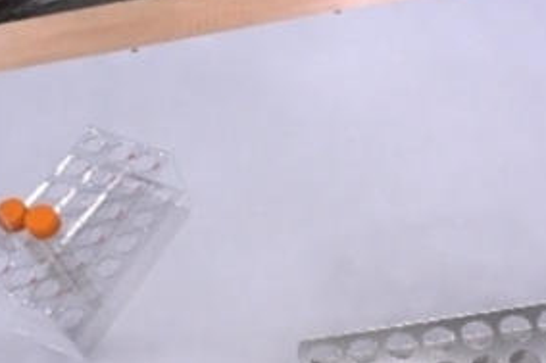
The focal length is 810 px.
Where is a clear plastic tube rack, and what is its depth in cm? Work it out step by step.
Position in the image: (124, 229)
Endpoints: (15, 332), (145, 146)
Span in the image = √((145 - 15)² + (332 - 146)²) = 227 px
Physical span ≈ 16.7 cm
Depth = focal length · physical span / span in the image = 810 · 16.7 / 227 = 59.6 cm
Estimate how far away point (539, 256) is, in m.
0.61
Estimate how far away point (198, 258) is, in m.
0.64
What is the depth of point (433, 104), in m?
0.70
